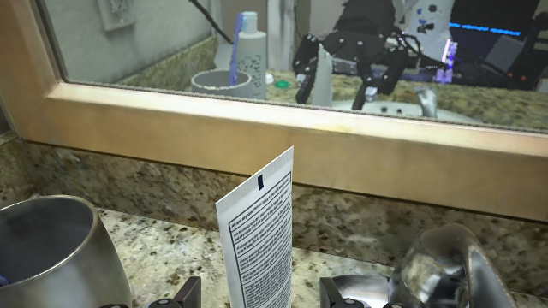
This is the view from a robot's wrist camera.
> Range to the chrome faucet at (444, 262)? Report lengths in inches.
~7.7 inches
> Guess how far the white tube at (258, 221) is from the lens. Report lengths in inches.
~6.6 inches
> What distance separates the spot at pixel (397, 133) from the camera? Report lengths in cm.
~25.0 centimeters
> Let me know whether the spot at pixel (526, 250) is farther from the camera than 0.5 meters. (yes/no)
no
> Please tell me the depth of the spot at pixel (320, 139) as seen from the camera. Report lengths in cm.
~26.7 centimeters
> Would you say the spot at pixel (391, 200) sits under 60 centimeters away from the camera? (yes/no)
yes
